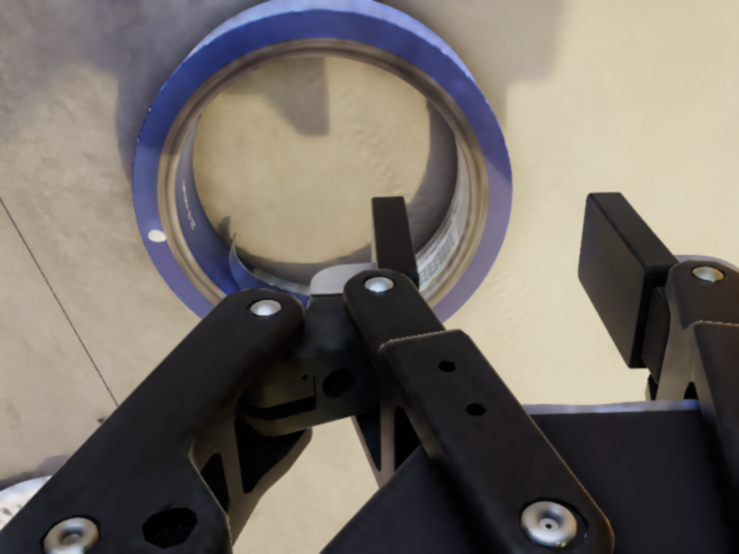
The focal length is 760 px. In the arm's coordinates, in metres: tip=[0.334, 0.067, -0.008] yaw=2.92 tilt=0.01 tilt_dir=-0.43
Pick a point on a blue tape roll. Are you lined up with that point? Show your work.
Blue tape roll: at (447, 264)
Where the gripper would land: (477, 194)
Offset right in the image ≈ -0.007 m
Offset up in the image ≈ -0.021 m
Image right, in the arm's axes = (cos(yaw), sin(yaw)) = (cos(2.92), sin(2.92)) = (-0.976, 0.220)
Image up, in the arm's axes = (-sin(yaw), cos(yaw)) = (-0.220, -0.976)
Move = offset right * image right + offset up * image up = -0.007 * (-0.976, 0.220) + (-0.021) * (-0.220, -0.976) = (0.011, 0.019) m
Goal = tip + move = (0.334, 0.067) + (0.011, 0.019) = (0.345, 0.086) m
Distance to move = sqrt(0.011^2 + 0.019^2) = 0.022 m
Lined up (within 0.02 m)? 0.022 >= 0.02, so no
